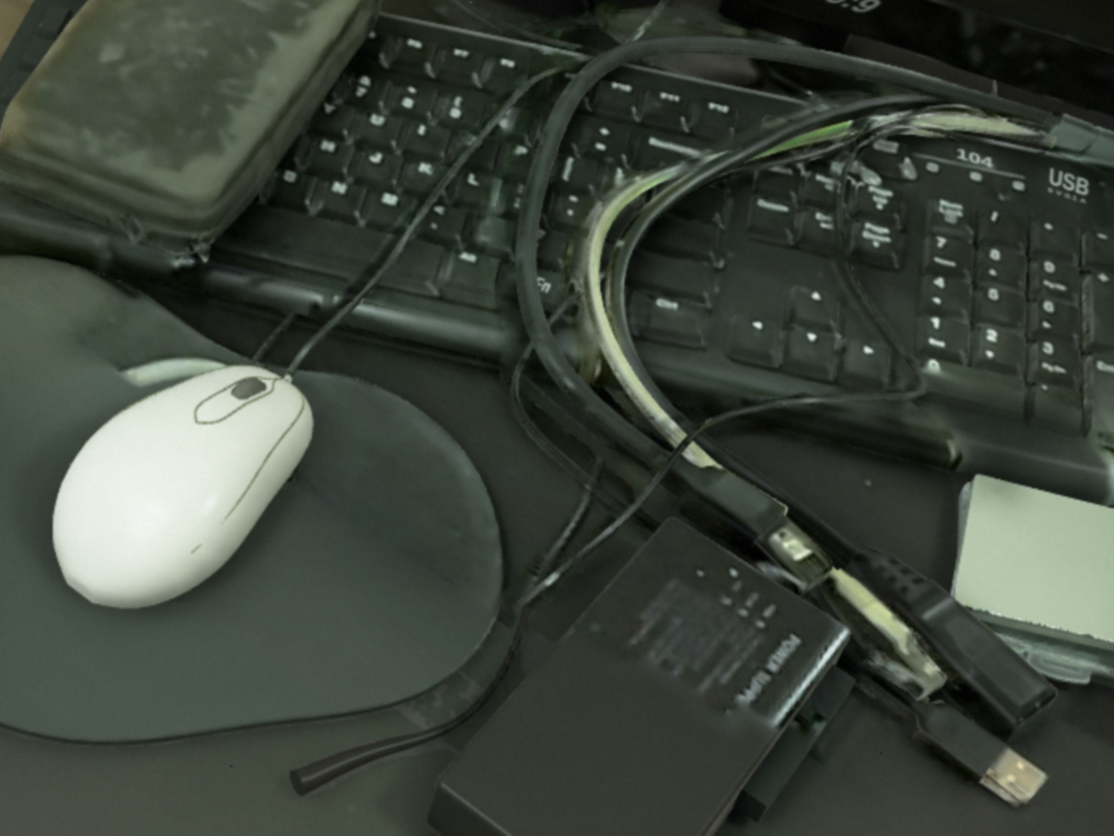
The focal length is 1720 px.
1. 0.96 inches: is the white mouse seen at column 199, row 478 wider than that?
yes
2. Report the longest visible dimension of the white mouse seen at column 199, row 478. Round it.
Measured end to end, the white mouse seen at column 199, row 478 is approximately 4 inches.
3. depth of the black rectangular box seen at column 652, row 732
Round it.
The black rectangular box seen at column 652, row 732 sits 19 inches from the camera.
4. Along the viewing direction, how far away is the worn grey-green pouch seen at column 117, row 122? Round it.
In camera coordinates, the worn grey-green pouch seen at column 117, row 122 has a depth of 24 inches.
